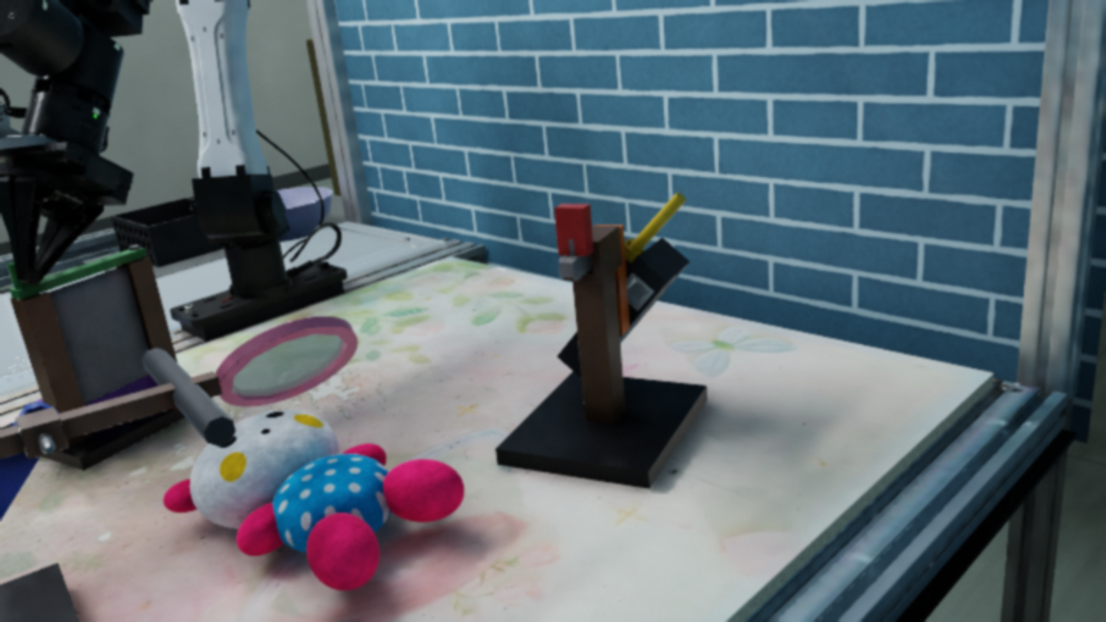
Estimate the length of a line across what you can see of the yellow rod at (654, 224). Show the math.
Real size ≈ 5.8 cm
Opposite edges: (632, 250), (682, 195)
Size in pixels = sqrt((682 - 632)^2 + (250 - 195)^2) = 74 px
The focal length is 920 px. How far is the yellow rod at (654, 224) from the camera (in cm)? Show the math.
Depth = focal length * real size / size in pixels = 920 * 5.8 / 74 = 72.1 cm
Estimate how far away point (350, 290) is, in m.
1.149
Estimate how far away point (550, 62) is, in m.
1.066
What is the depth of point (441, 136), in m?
1.257
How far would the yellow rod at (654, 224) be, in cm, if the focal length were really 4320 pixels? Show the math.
Depth = focal length * real size / size in pixels = 4320 * 5.8 / 74 = 338.6 cm
